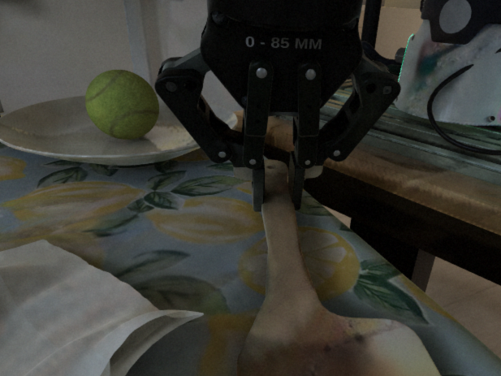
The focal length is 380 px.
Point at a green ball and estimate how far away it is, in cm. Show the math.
Pixel: (106, 98)
Edges: (122, 70), (122, 138)
Apparent size = 138 - 70 = 68 px
True size ≈ 6.4 cm
Depth = focal length * true size / apparent size = 380 * 6.4 / 68 = 35.8 cm
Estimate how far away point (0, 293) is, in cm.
17.6
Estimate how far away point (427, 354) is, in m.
0.158
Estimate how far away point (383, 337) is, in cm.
16.4
